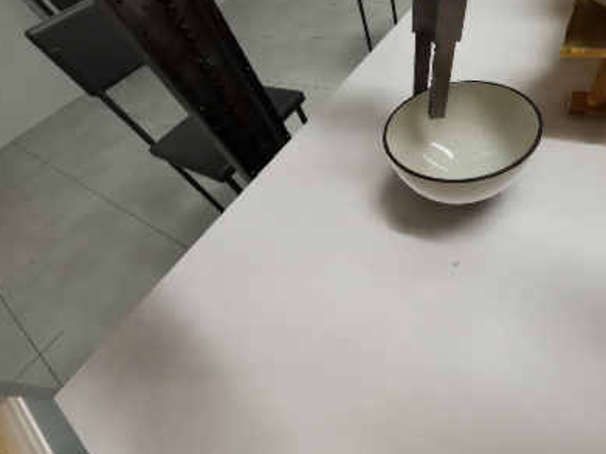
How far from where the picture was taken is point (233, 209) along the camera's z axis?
34.3 cm

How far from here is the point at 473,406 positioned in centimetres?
16.1

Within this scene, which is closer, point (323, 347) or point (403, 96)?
point (323, 347)

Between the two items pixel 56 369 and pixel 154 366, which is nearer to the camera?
pixel 154 366

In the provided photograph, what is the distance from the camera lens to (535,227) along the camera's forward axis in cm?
19.3

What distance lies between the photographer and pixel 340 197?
29.1cm

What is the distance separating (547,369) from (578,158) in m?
0.18

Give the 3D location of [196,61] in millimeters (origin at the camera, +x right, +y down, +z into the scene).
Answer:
(-170, -288, 558)

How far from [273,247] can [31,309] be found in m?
1.82

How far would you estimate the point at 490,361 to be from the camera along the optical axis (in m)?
0.17

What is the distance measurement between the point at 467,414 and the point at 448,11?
24.8cm

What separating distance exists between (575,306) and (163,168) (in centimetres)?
210.4

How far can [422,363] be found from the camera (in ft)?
0.61

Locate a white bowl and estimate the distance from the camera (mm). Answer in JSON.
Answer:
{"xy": [461, 147], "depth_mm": 243}

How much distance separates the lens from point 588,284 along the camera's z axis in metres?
0.16

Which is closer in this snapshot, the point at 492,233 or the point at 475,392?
the point at 475,392

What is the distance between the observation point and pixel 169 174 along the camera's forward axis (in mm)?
1933

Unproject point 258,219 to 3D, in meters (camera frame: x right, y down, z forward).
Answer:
(-0.037, -0.009, 0.320)
